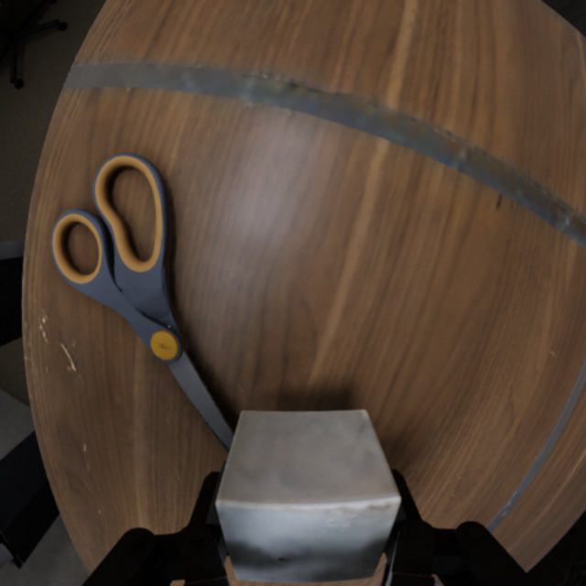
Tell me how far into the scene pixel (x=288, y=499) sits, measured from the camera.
7.2 centimetres
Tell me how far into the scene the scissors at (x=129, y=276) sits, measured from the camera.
14.5 centimetres
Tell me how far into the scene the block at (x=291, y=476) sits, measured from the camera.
8.2 centimetres
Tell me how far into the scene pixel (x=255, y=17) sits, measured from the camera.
13.0 centimetres
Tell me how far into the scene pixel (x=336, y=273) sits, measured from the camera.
15.9 centimetres
